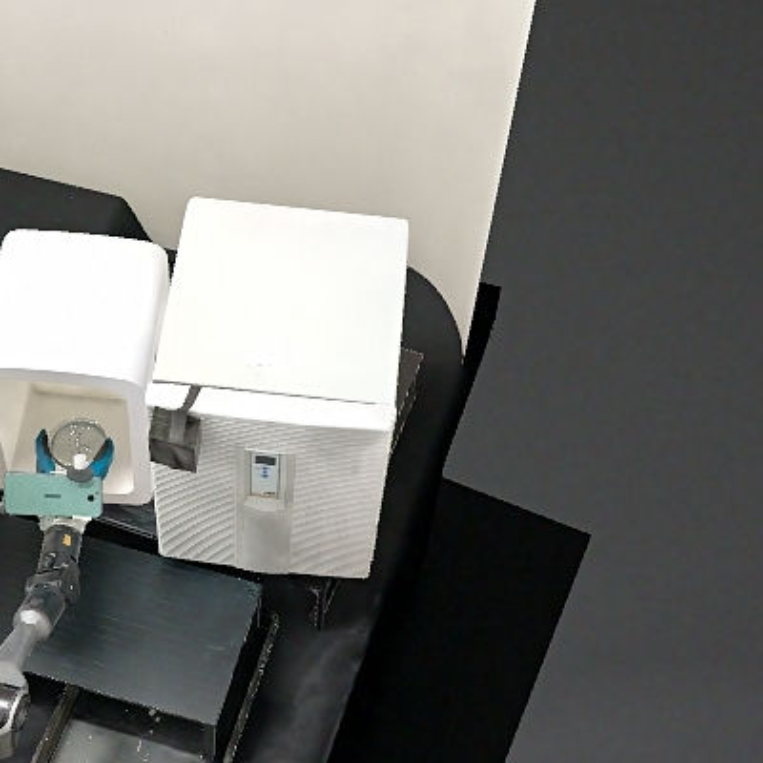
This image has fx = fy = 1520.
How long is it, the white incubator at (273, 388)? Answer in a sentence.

The object referred to as the white incubator at (273, 388) is roughly 0.57 metres long.

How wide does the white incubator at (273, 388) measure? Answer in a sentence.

The white incubator at (273, 388) is roughly 0.33 metres across.

